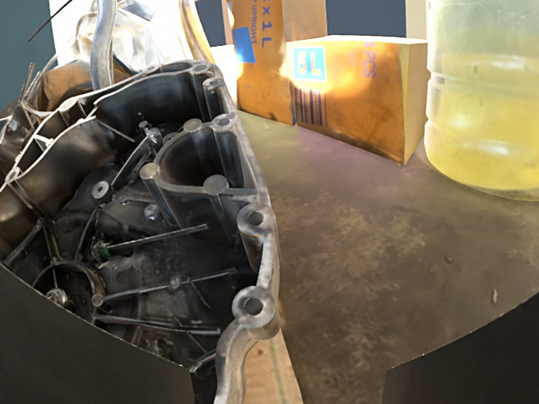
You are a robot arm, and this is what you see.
shift to point the jaws at the yellow plastic jug near <487, 109>: right: 0.281 m, then up: 0.156 m
forward distance from the gripper tips along the gripper's pointing direction to the yellow plastic jug near <487, 109>: 0.298 m
point <113, 110> forward distance from tips along the gripper's pointing direction: 0.215 m
